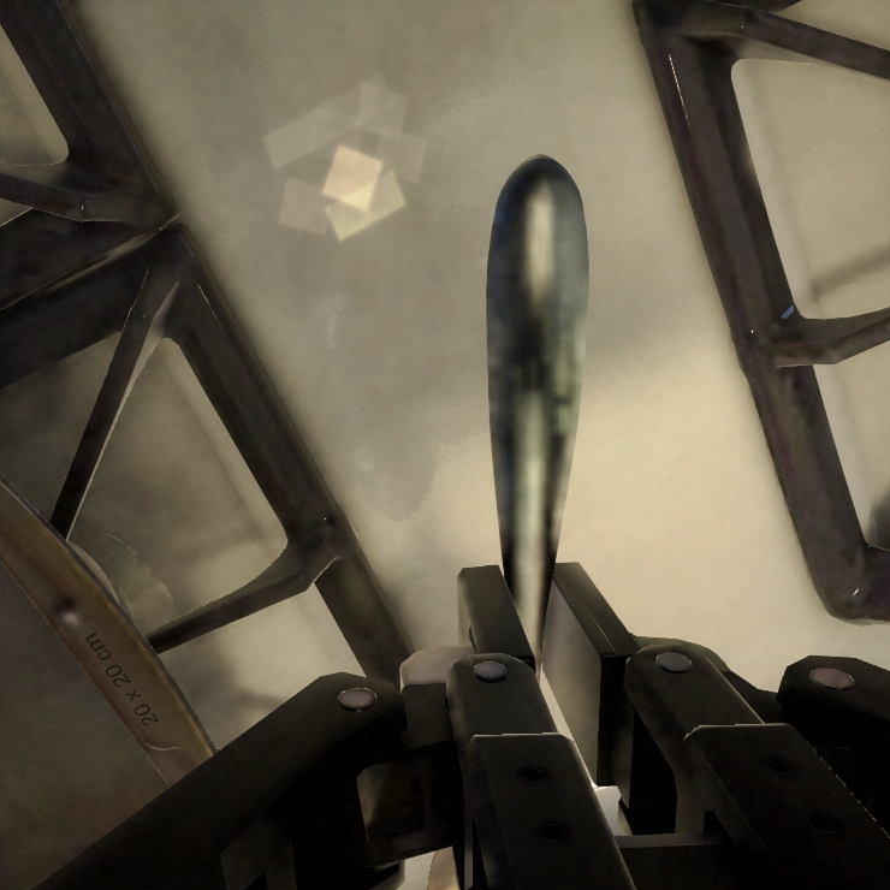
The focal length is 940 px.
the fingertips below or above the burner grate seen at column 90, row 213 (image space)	below
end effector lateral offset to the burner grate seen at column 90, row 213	left 9.9 centimetres
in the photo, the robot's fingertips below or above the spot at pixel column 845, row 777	above
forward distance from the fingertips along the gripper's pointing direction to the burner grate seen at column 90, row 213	10.5 centimetres
